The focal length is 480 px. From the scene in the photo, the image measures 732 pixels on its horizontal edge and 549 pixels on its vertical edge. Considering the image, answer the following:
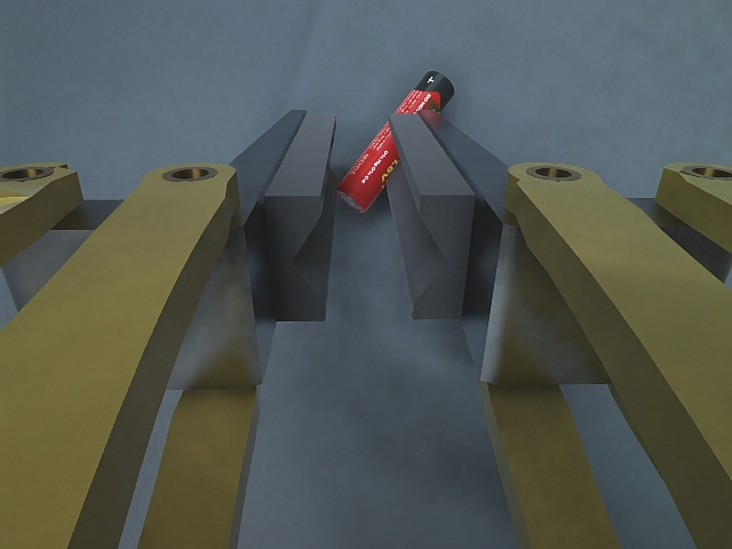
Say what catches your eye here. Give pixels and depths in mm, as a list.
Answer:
- red battery (382, 148): 129 mm

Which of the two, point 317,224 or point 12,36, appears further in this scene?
point 12,36

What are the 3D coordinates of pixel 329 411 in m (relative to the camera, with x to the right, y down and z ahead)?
(-0.010, 0.038, 0.134)

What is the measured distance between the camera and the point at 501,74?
0.154 meters

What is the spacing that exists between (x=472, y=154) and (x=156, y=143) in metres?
0.120

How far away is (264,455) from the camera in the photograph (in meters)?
0.133

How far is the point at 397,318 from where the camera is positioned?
0.455 ft

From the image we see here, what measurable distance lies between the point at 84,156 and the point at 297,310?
0.130 meters

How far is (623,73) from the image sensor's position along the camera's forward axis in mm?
150

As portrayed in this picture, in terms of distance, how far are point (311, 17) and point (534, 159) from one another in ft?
0.296

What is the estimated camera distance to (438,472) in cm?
12.8

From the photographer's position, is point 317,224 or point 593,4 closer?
point 317,224

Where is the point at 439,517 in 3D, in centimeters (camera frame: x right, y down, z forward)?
(1.9, 6.4, 12.6)

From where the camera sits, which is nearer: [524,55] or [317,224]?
[317,224]

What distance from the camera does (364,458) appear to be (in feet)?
0.429

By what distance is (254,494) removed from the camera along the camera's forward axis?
0.430 feet

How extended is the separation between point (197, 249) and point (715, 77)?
173 millimetres

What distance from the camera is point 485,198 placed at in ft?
0.200
